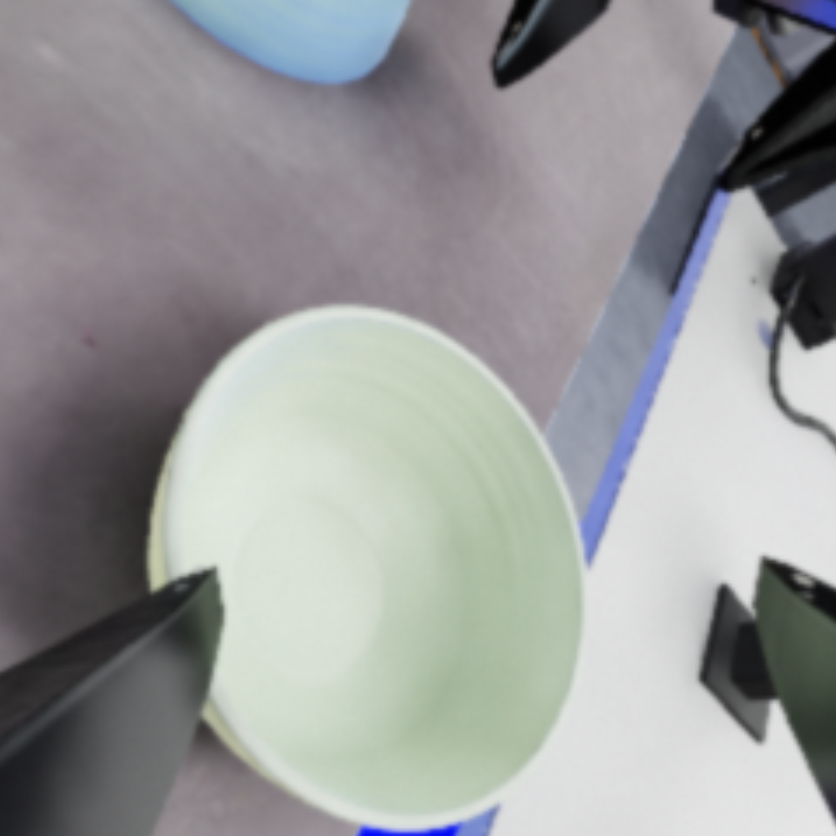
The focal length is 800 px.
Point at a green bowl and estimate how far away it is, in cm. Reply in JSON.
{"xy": [438, 694], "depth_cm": 25.0}
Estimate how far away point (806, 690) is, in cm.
11.6
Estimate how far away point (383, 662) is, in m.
0.252
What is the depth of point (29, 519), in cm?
19.9
